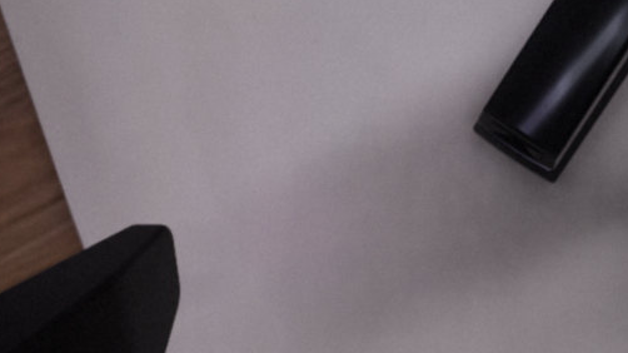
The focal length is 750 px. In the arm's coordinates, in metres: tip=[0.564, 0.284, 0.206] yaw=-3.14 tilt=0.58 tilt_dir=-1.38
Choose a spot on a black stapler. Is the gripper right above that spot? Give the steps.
Black stapler: pixel (601, 36)
Where the gripper would land: (526, 259)
Offset right in the picture ≈ 0.025 m
Offset up in the picture ≈ 0.074 m
Picture right, in the arm's axes = (cos(yaw), sin(yaw)) = (cos(-3.14), sin(-3.14)) = (-1.000, -0.002)
Picture up, in the arm's axes = (-sin(yaw), cos(yaw)) = (0.002, -1.000)
Move = offset right × picture right + offset up × picture up = 0.025 × (-1.000, -0.002) + 0.074 × (0.002, -1.000) = (-0.025, -0.074) m
Goal = tip + move = (0.564, 0.284) + (-0.025, -0.074) = (0.539, 0.210) m
Distance to move = √((-0.025)² + (-0.074)²) = 0.078 m
Lined up (within 0.02 m)? 0.078 ≥ 0.02, so no
